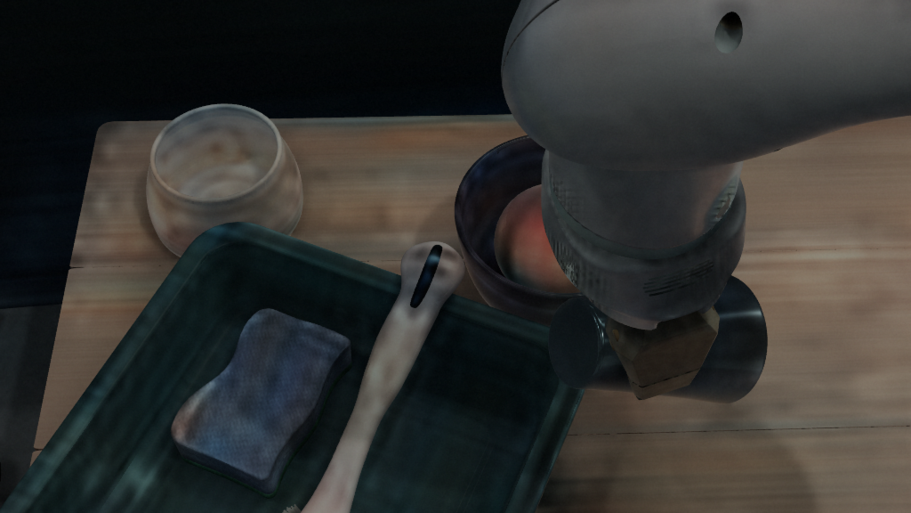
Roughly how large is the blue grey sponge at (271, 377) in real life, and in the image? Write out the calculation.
Actual span ≈ 11.6 cm
Edges: (214, 473), (306, 321)
Span in pixels = sqrt((306 - 214)^2 + (473 - 321)^2) = 178 px
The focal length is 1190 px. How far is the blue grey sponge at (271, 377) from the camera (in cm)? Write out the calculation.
Distance from the camera = focal length * actual span / span in pixels = 1190 * 11.6 / 178 = 77.6 cm
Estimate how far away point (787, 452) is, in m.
0.78
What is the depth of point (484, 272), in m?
0.76
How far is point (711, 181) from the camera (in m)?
0.45
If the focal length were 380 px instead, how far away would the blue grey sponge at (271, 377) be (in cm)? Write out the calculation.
Distance from the camera = focal length * actual span / span in pixels = 380 * 11.6 / 178 = 24.8 cm
